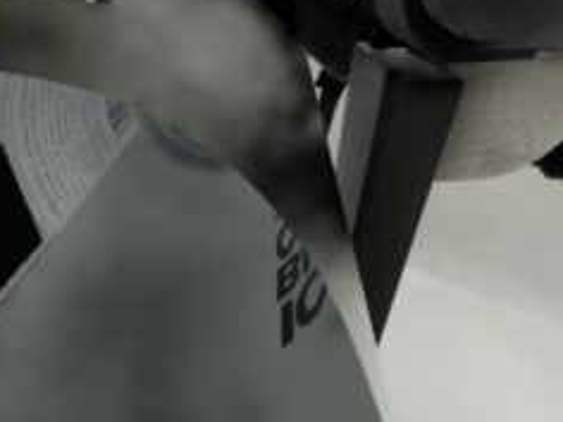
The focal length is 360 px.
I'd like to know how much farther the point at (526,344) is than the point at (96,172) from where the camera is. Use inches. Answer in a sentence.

The gap is 3.9in.

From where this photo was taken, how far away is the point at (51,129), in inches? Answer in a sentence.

Its depth is about 3.1in.

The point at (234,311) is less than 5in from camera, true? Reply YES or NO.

YES

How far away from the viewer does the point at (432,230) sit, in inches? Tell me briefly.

8.5in or so.

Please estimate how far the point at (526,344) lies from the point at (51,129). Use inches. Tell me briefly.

About 8.6in, straight-line.

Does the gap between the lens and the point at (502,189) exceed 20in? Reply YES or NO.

NO

